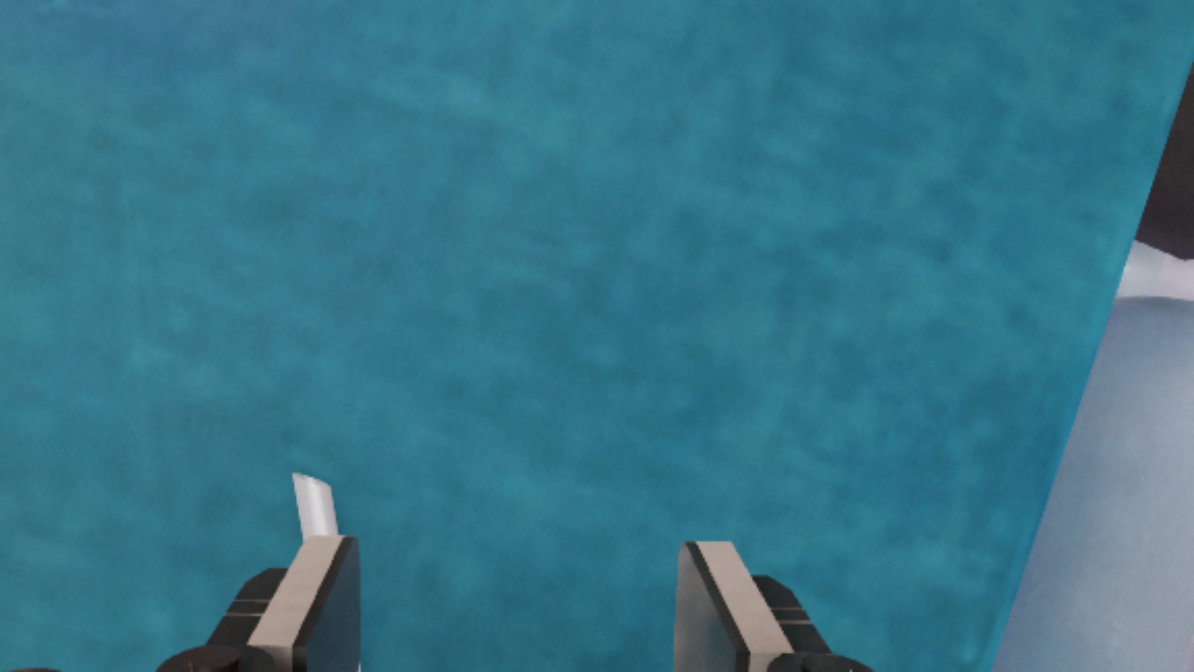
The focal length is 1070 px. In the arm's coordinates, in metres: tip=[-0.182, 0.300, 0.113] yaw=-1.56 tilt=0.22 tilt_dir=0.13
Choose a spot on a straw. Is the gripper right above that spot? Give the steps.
Straw: pixel (316, 500)
Going straight down, the gripper lands at: (529, 481)
Gap right in the image: about -0.064 m
Gap up in the image: about -0.006 m
Image right, in the arm's axes = (cos(yaw), sin(yaw)) = (cos(-1.56), sin(-1.56)) = (0.011, -1.000)
Image up, in the arm's axes = (-sin(yaw), cos(yaw)) = (1.000, 0.011)
Move = gap right * image right + gap up * image up = -0.064 * (0.011, -1.000) + (-0.006) * (1.000, 0.011) = (-0.007, 0.064) m
New position = tip + move = (-0.182, 0.300) + (-0.007, 0.064) = (-0.189, 0.364) m
Length of the move = sqrt((-0.007)^2 + 0.064^2) = 0.064 m
Lined up (within 0.02 m)? 0.064 >= 0.02, so no
